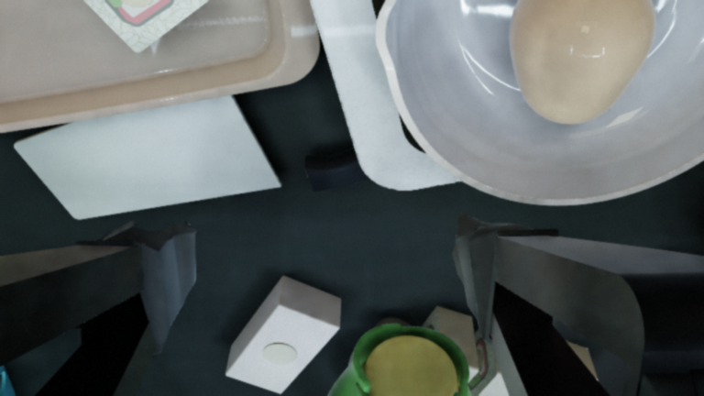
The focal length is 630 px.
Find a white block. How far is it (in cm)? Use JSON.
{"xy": [269, 343], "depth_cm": 33.8}
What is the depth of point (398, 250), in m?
0.32
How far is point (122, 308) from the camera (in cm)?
12.7
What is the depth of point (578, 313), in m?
0.09
